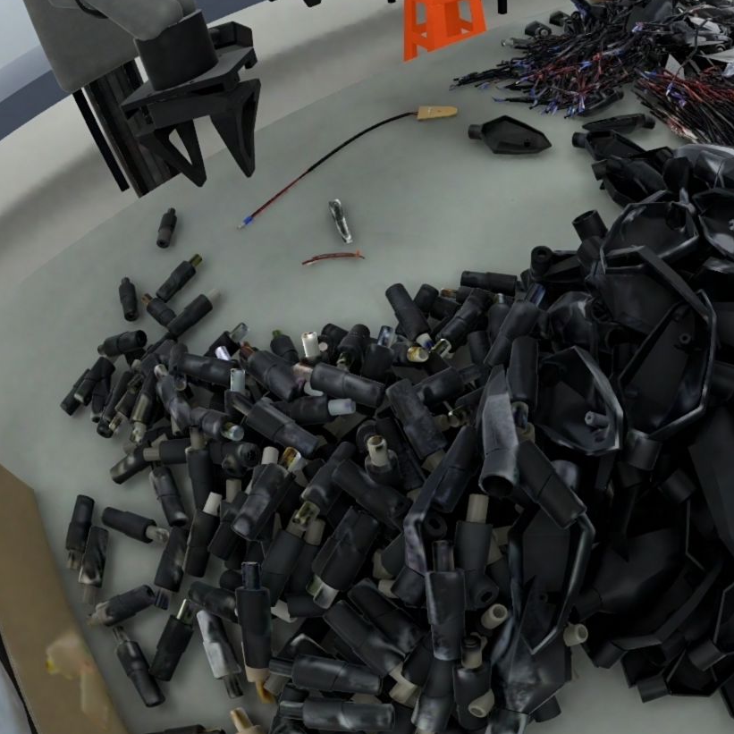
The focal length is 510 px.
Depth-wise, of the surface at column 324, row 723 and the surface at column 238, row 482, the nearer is the surface at column 324, row 723.
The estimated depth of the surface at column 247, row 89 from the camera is 34 cm.
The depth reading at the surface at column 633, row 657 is 22 cm.
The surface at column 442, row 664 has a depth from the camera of 21 cm.
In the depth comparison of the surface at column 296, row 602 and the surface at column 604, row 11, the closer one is the surface at column 296, row 602.
